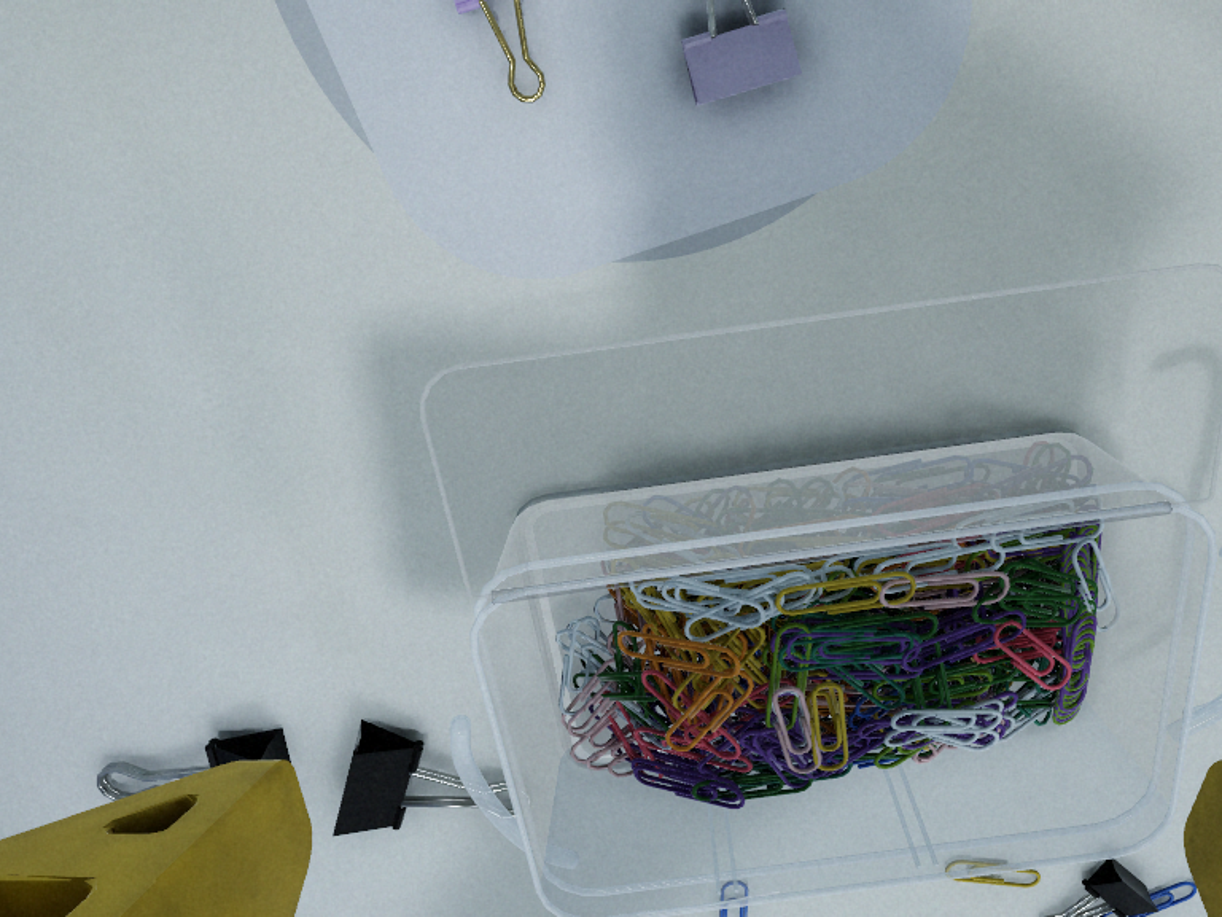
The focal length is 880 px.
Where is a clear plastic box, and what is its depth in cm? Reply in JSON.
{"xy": [710, 448], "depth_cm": 15.0}
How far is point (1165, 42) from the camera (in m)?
0.169
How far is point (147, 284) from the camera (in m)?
0.178
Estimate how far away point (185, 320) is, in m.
0.182
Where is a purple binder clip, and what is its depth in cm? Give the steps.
Location: (716, 74)
Edges: (684, 57), (790, 31)
Span in pixels = sqrt((790 - 684)**2 + (57 - 31)**2) = 109 px
True span ~ 2.0 cm
Distance from the camera = focal length * true span / span in pixels = 880 * 2.0 / 109 = 16.1 cm
